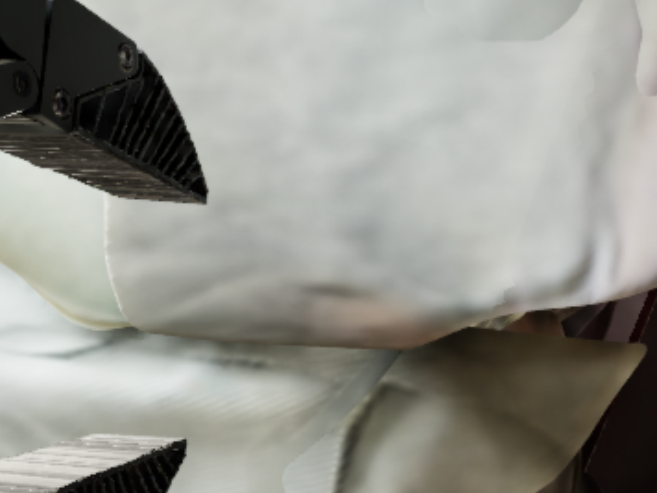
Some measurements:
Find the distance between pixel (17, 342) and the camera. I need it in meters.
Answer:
0.269m from the camera.
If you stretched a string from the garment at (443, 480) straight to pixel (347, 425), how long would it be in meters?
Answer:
Around 0.039m.
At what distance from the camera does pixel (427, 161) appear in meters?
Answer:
Looks like 0.237m.
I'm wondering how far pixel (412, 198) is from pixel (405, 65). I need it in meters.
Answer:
Roughly 0.054m in a straight line.
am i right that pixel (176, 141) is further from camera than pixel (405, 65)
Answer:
no
